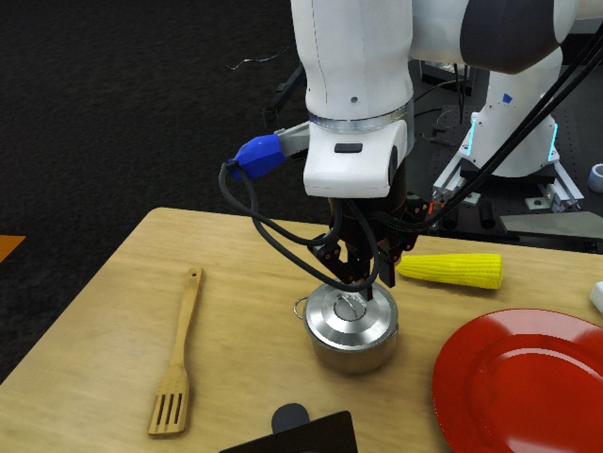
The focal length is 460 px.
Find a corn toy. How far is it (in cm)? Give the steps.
Location: (420, 268)
Edges: (397, 271), (502, 271)
Size in the image = 502 - 397 = 105 px
True size ≈ 14.4 cm
Distance = focal length · true size / size in the image = 460 · 14.4 / 105 = 63.1 cm
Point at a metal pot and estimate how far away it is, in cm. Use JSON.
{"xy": [325, 351], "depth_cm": 56.8}
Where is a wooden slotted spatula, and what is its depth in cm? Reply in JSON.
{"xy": [177, 380], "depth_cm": 59.5}
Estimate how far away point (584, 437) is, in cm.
48.7
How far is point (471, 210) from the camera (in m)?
0.89
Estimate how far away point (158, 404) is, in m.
0.58
